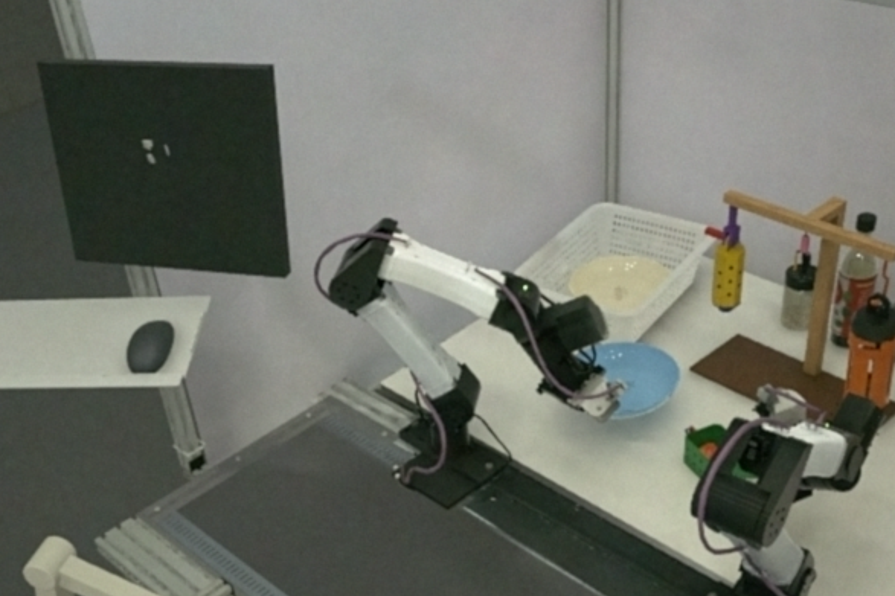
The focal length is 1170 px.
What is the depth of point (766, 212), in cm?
183.3
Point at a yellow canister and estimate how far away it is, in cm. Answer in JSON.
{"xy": [732, 264], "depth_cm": 192.9}
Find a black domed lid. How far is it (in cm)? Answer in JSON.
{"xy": [885, 330], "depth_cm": 176.0}
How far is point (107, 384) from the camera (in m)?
1.60
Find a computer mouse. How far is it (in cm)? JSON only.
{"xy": [145, 345], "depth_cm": 160.5}
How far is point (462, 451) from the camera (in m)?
1.94
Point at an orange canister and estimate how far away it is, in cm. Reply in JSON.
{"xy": [885, 355], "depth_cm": 179.0}
